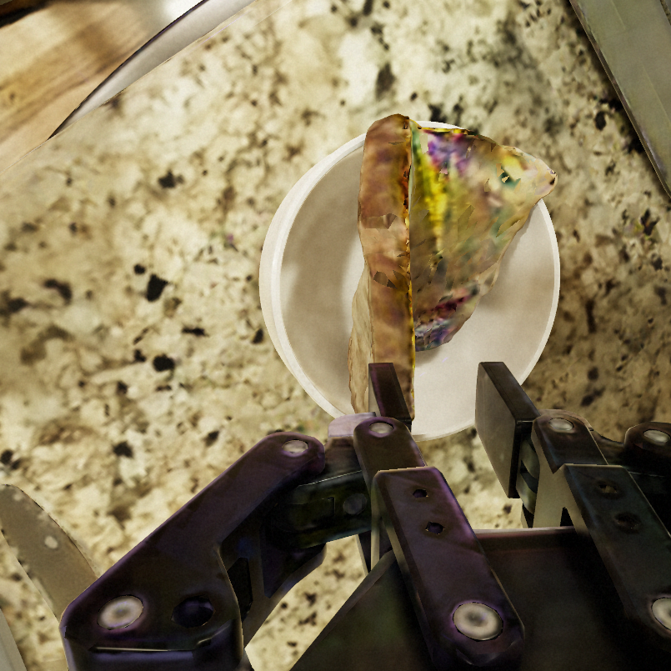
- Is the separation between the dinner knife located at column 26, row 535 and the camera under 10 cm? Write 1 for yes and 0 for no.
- 0
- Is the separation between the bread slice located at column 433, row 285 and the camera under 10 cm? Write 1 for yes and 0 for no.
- 0
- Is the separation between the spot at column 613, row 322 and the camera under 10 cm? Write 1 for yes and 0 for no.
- 0
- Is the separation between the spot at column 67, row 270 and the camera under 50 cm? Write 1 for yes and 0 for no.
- 1
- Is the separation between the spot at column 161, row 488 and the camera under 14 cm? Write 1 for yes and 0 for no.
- 0
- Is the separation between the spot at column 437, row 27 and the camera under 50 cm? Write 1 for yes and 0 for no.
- 1
